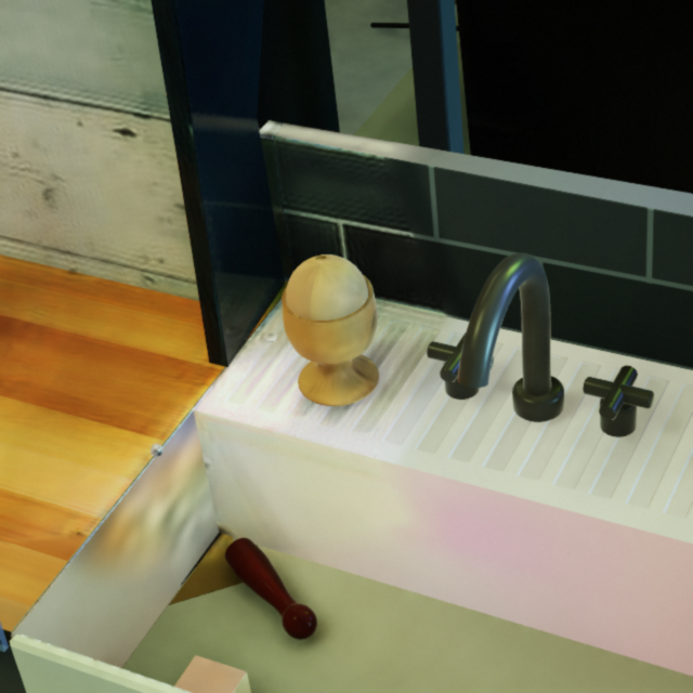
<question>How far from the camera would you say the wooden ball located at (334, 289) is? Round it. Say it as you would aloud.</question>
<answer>Eighty centimetres</answer>
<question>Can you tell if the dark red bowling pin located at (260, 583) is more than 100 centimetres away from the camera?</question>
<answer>No</answer>
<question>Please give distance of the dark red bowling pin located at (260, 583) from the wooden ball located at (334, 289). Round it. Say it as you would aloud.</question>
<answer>Seventeen centimetres</answer>
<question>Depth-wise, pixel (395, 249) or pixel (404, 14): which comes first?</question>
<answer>Pixel (395, 249)</answer>
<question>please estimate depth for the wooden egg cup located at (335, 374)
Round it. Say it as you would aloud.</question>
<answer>Eighty-four centimetres</answer>
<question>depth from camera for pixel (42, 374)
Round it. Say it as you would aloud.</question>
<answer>Eighty-eight centimetres</answer>
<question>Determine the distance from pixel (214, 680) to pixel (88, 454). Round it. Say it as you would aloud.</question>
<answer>Thirteen centimetres</answer>
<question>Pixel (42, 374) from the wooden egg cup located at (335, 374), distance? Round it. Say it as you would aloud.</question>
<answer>Seventeen centimetres</answer>
